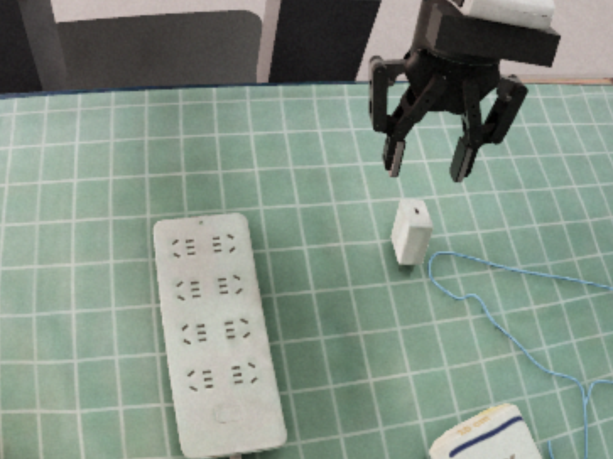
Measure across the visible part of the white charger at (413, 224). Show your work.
Physical size ≈ 6.5 cm
Endpoints: (404, 264), (419, 201)
Apparent size = √((419 − 404)² + (264 − 201)²) = 65 px
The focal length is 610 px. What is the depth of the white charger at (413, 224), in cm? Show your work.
Distance from the camera = focal length × physical size / apparent size = 610 × 6.5 / 65 = 61.0 cm
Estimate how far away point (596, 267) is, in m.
0.67
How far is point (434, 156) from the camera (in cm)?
70.1
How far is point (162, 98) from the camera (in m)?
0.66
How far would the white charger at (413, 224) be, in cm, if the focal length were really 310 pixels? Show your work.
Distance from the camera = focal length × physical size / apparent size = 310 × 6.5 / 65 = 31.0 cm
